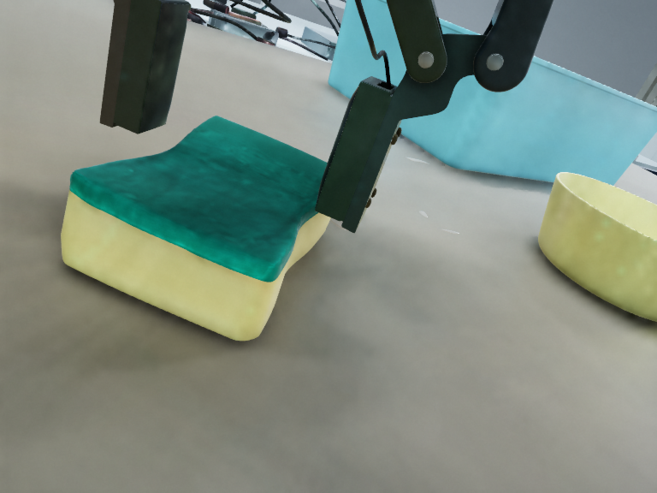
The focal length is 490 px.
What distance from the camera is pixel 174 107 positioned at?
32.1 cm

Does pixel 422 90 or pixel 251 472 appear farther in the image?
pixel 422 90

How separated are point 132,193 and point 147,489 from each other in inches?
3.15

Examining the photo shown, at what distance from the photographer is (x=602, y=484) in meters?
0.15

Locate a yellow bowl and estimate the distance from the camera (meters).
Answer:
(599, 239), 0.271 meters

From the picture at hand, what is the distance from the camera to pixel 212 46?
1.769 feet

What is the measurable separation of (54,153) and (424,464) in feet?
0.63

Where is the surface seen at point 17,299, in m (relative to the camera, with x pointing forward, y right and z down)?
(0.136, -0.086, 0.015)

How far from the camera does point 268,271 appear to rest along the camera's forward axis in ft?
0.45

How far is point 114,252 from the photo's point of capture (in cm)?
14.5

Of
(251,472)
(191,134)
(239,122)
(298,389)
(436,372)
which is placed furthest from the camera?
(239,122)

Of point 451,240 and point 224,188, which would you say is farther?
point 451,240

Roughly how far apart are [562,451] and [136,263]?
0.479 ft

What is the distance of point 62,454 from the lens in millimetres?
104

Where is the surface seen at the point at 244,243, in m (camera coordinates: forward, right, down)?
(0.141, -0.024, -0.001)

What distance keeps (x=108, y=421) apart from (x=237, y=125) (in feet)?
0.48

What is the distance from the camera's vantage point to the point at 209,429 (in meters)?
0.12

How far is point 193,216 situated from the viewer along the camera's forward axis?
0.14 meters
